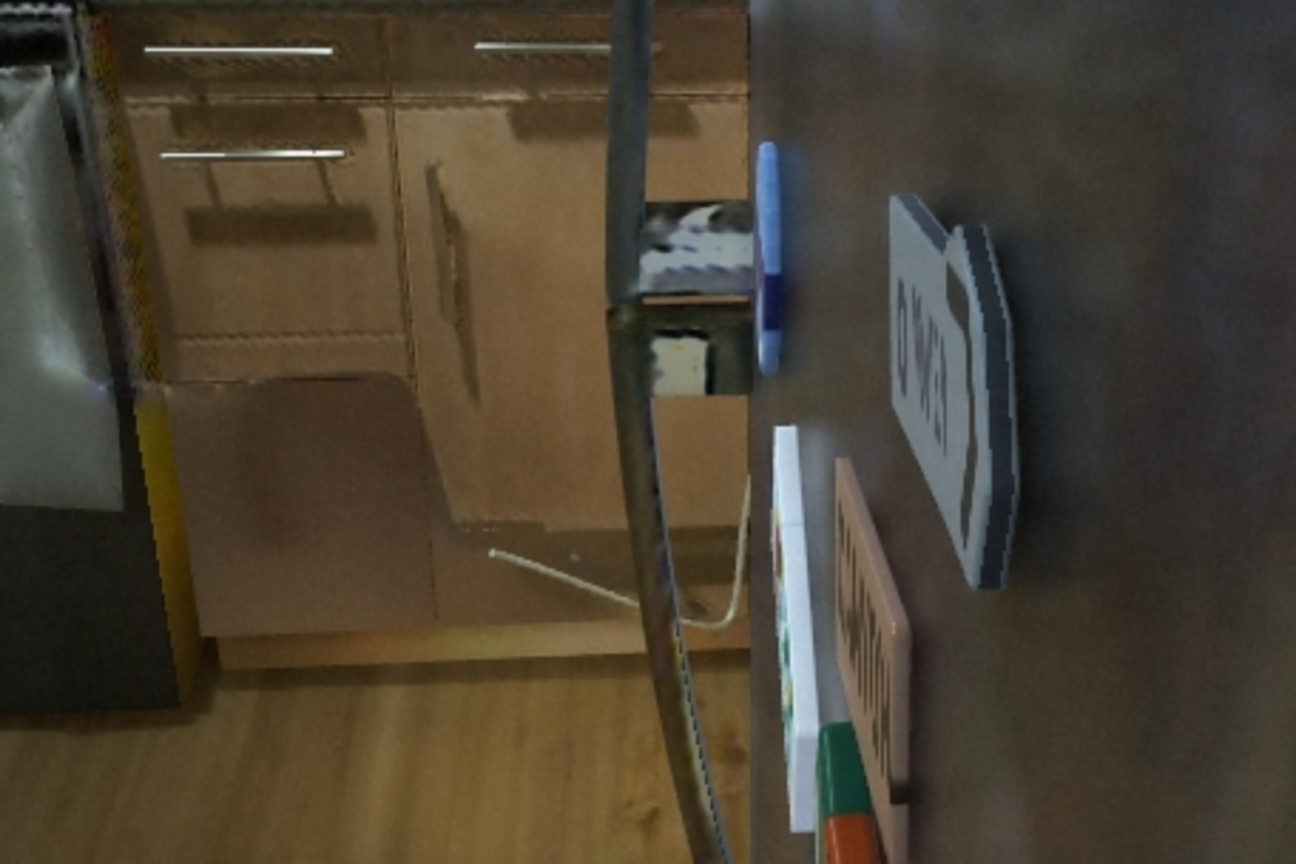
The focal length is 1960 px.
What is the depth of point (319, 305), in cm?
218.6
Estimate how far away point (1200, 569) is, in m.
0.145
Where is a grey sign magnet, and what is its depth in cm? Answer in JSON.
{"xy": [936, 297], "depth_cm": 23.8}
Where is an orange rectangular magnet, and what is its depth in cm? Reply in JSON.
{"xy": [873, 652], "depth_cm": 32.3}
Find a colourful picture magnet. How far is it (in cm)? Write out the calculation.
Location: (797, 729)
Edges: (782, 426), (809, 832)
Size in the image = √((809 − 782)² + (832 − 426)²) = 407 px
Real size ≈ 10.5 cm
Depth = focal length × real size / size in the image = 1960 × 10.5 / 407 = 50.6 cm
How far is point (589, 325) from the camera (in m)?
2.236
